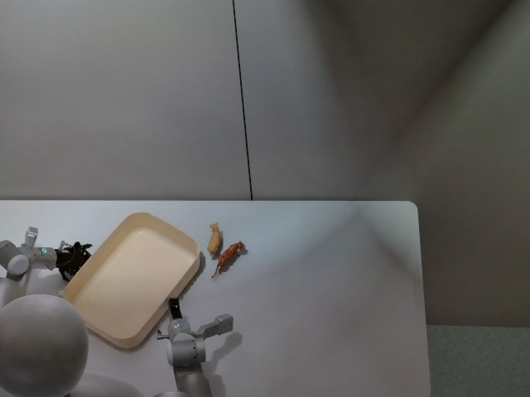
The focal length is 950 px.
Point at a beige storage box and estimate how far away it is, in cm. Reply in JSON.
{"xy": [128, 255], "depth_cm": 263.9}
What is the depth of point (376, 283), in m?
2.563
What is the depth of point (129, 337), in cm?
250.2
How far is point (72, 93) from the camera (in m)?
2.385
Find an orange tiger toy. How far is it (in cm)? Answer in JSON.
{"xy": [223, 260], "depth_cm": 256.3}
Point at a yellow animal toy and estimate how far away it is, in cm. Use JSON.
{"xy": [215, 235], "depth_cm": 260.6}
